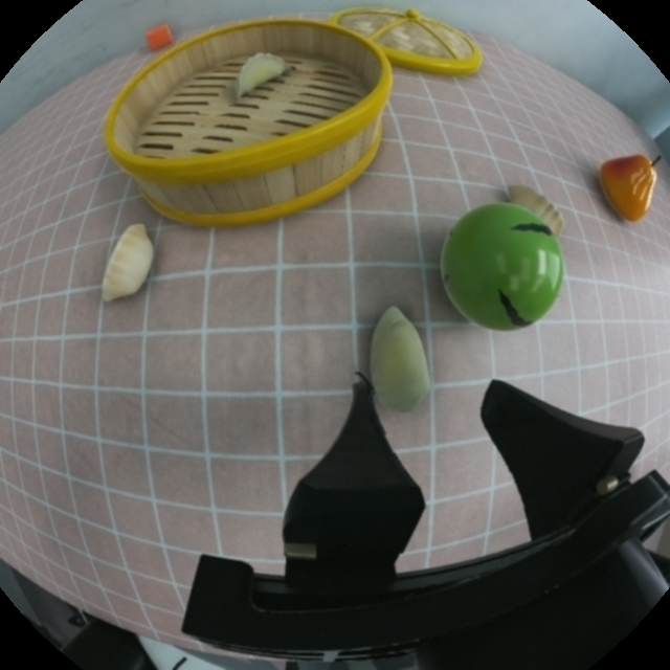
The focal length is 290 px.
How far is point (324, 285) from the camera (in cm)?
17.7
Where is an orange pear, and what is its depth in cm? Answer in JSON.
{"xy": [617, 186], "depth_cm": 18.2}
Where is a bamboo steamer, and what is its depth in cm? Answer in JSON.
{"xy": [296, 185], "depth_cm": 15.9}
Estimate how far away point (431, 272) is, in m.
0.182
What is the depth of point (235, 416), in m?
0.163
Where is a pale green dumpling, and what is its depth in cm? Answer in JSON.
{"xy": [399, 347], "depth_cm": 15.1}
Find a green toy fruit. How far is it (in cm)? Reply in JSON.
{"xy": [486, 275], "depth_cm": 12.1}
